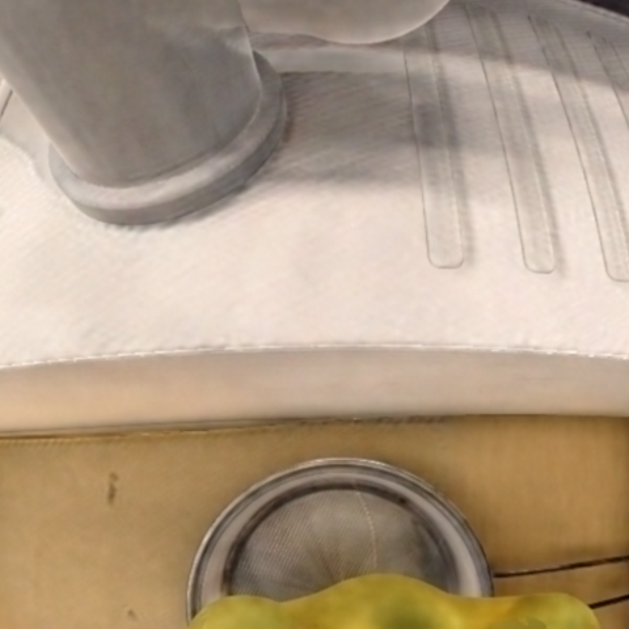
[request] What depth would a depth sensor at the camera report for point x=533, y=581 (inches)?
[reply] 5.5in
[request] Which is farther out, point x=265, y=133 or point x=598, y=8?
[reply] point x=598, y=8
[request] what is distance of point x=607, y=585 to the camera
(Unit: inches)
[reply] 5.3in
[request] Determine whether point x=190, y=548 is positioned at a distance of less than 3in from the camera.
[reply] no
